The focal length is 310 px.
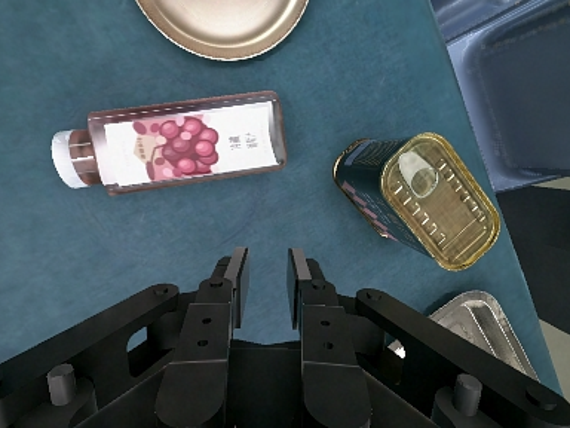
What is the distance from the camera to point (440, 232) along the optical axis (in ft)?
0.716

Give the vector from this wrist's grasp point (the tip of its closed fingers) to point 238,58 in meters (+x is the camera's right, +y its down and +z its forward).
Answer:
(-0.028, -0.147, 0.085)

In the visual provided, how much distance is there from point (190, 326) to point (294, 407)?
32mm

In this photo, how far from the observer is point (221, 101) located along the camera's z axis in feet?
0.710

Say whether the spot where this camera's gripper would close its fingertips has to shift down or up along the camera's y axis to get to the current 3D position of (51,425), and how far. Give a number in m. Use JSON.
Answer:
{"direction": "down", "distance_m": 0.017}

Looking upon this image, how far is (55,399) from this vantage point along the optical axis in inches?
2.68

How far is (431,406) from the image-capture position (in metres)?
0.086

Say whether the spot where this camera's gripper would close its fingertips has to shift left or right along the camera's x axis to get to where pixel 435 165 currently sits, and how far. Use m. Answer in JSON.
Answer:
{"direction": "right", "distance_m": 0.106}

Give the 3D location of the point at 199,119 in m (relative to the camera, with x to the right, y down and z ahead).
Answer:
(-0.060, -0.066, 0.214)

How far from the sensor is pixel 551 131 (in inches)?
15.78

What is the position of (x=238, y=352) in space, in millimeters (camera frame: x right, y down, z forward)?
(-12, 36, 79)

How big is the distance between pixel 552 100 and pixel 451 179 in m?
0.283

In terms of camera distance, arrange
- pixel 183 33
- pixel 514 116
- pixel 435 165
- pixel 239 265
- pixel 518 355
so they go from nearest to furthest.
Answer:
pixel 239 265 < pixel 435 165 < pixel 183 33 < pixel 518 355 < pixel 514 116

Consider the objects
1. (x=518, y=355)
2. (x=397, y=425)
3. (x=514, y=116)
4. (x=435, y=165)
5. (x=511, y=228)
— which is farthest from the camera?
(x=511, y=228)

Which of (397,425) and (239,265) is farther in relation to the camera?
(239,265)

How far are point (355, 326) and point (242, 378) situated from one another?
4.9cm

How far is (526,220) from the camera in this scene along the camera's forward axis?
47.3cm

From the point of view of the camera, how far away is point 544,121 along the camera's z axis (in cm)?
40.2

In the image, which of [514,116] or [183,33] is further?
[514,116]

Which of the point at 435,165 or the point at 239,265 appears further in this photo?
the point at 435,165

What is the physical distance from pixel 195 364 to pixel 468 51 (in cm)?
53.2

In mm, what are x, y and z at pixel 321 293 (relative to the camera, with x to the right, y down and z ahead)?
(12, 28, 109)

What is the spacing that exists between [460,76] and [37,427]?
557mm

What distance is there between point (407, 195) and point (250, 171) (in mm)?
110

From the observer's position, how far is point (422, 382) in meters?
0.088

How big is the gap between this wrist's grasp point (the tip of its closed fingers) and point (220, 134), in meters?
0.114

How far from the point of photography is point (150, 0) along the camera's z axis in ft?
0.738
